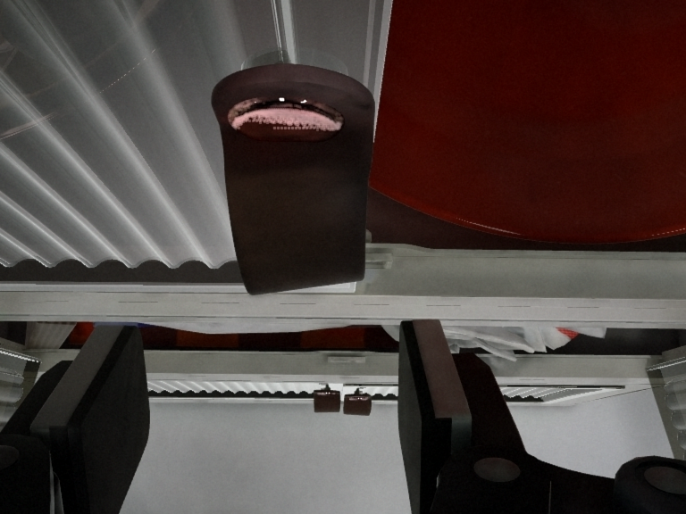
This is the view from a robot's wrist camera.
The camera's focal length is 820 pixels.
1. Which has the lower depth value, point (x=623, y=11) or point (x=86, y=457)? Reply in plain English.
Point (x=86, y=457), by the look of it.
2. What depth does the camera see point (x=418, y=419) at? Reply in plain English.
Close to 0.107 m.
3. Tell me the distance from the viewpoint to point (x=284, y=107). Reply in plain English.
Around 0.098 m.
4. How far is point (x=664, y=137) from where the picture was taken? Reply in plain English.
Depth: 0.274 m.
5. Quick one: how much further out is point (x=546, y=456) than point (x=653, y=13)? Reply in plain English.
Looks like 0.507 m.
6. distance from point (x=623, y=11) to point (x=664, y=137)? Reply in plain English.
Around 0.051 m.
